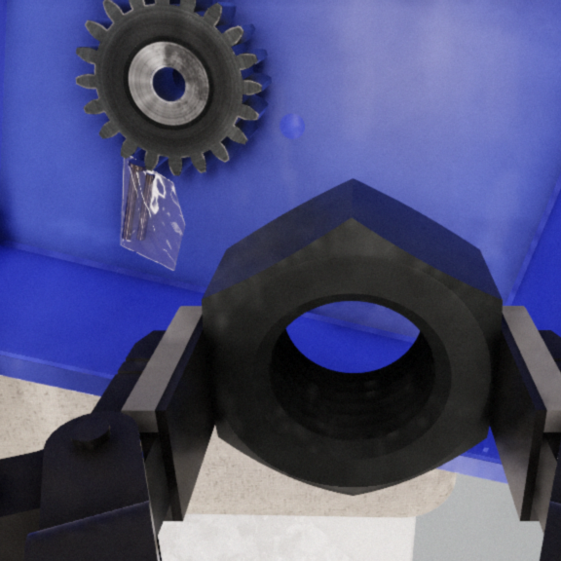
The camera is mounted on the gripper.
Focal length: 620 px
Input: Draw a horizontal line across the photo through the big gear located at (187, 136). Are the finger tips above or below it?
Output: below
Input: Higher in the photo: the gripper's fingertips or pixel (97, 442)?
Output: the gripper's fingertips
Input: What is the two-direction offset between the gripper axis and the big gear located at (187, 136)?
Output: 46 millimetres to the left, 30 millimetres up
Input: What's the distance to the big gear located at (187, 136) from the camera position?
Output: 173 millimetres
